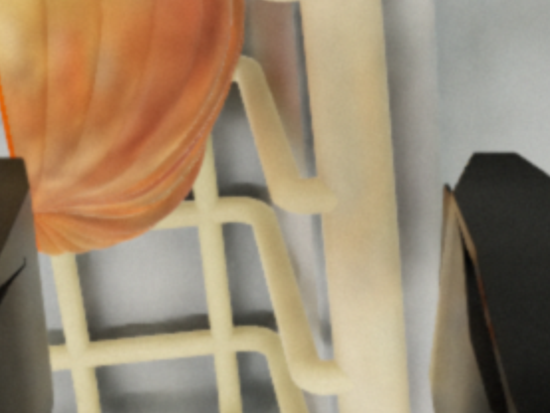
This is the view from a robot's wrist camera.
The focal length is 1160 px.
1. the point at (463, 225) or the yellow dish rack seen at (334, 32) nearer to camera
the point at (463, 225)
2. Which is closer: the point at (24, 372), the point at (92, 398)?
the point at (24, 372)
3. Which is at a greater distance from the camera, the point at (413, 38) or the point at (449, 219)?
the point at (413, 38)
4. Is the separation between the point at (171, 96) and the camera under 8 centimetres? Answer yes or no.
no
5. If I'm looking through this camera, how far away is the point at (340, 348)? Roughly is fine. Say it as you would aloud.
fourteen centimetres
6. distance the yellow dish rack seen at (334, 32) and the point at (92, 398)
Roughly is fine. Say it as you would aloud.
ten centimetres
